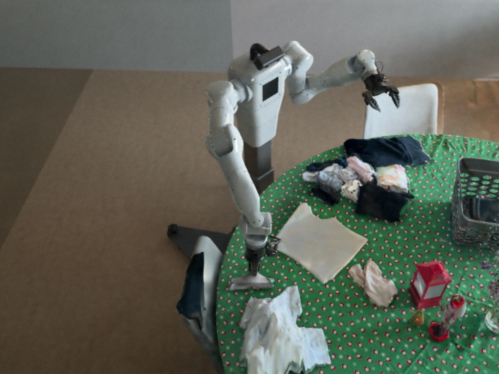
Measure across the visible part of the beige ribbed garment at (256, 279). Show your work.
True size ≈ 17.6 cm
Endpoints: (228, 281), (274, 279)
Size in pixels = √((274 - 228)² + (281 - 279)²) = 46 px
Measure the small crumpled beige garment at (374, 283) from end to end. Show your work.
True size ≈ 18.4 cm
Endpoints: (355, 264), (391, 301)
Size in pixels = √((391 - 355)² + (301 - 264)²) = 52 px
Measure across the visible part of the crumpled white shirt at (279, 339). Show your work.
True size ≈ 27.1 cm
Endpoints: (268, 298), (288, 372)
Size in pixels = √((288 - 268)² + (372 - 298)²) = 77 px
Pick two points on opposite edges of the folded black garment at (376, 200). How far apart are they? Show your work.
True size ≈ 19.6 cm
Endpoints: (359, 192), (404, 213)
Size in pixels = √((404 - 359)² + (213 - 192)²) = 50 px
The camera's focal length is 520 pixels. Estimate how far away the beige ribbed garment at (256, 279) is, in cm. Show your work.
Distance = focal length · true size / size in pixels = 520 · 17.6 / 46 = 199.0 cm
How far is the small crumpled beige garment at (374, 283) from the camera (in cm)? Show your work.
Distance = focal length · true size / size in pixels = 520 · 18.4 / 52 = 184.0 cm
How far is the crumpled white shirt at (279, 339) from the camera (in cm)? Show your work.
Distance = focal length · true size / size in pixels = 520 · 27.1 / 77 = 183.0 cm
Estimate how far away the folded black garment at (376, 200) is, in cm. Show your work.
Distance = focal length · true size / size in pixels = 520 · 19.6 / 50 = 203.8 cm
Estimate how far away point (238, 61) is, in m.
2.082
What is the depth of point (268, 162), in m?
2.480
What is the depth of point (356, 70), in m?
2.312
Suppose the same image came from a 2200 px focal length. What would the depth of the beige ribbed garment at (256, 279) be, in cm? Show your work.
Distance = focal length · true size / size in pixels = 2200 · 17.6 / 46 = 841.7 cm
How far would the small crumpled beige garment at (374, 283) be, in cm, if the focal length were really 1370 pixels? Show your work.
Distance = focal length · true size / size in pixels = 1370 · 18.4 / 52 = 484.8 cm
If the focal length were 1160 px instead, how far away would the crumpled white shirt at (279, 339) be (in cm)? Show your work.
Distance = focal length · true size / size in pixels = 1160 · 27.1 / 77 = 408.3 cm
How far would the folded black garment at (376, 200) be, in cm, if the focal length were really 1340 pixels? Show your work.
Distance = focal length · true size / size in pixels = 1340 · 19.6 / 50 = 525.3 cm
